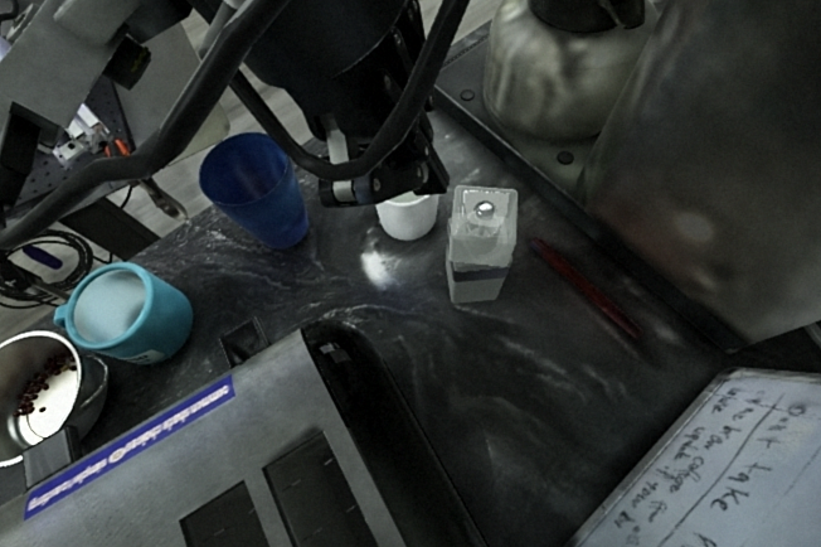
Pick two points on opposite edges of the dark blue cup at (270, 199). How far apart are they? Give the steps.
Physical size ≈ 13.1 cm
Edge pixels: (216, 145), (305, 234)
Size in pixels = √((305 - 216)² + (234 - 145)²) = 126 px
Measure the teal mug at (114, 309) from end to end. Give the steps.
Physical size ≈ 11.0 cm
Edge pixels: (77, 286), (178, 349)
Size in pixels = √((178 - 77)² + (349 - 286)²) = 119 px
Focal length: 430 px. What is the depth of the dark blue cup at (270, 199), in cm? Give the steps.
Distance = focal length · physical size / size in pixels = 430 · 13.1 / 126 = 44.7 cm
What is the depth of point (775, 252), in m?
0.29
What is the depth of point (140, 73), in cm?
17.4
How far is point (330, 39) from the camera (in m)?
0.15
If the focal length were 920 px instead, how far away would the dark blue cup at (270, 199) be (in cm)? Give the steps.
Distance = focal length · physical size / size in pixels = 920 · 13.1 / 126 = 95.7 cm
